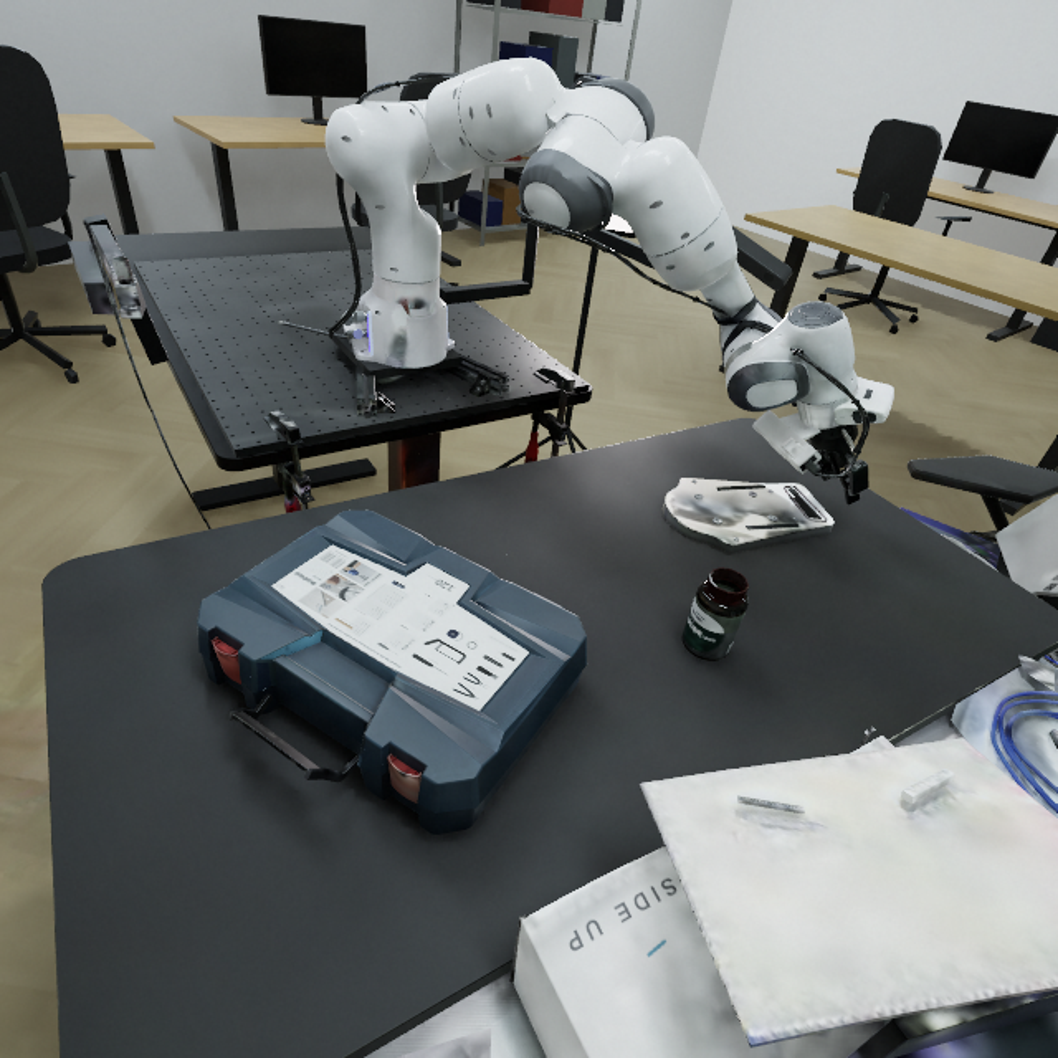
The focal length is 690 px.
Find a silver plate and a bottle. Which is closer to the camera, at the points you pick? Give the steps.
Silver plate: pixel (739, 503), depth ≈ 114.9 cm
Bottle: pixel (711, 640), depth ≈ 85.8 cm
Comparison: 85.8 < 114.9
Closer: bottle
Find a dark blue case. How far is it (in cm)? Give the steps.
Location: (367, 620)
Opposite edges: (224, 587), (533, 743)
Size in the image = sqrt((533 - 224)^2 + (743 - 587)^2) = 346 px
Physical size ≈ 38.6 cm
Distance from the camera = focal length * physical size / size in the image = 690 * 38.6 / 346 = 77.0 cm
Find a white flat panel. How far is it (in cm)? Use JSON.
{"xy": [941, 857], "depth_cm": 49.8}
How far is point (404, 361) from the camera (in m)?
1.177
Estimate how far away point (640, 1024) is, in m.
0.479
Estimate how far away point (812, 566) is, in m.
1.069
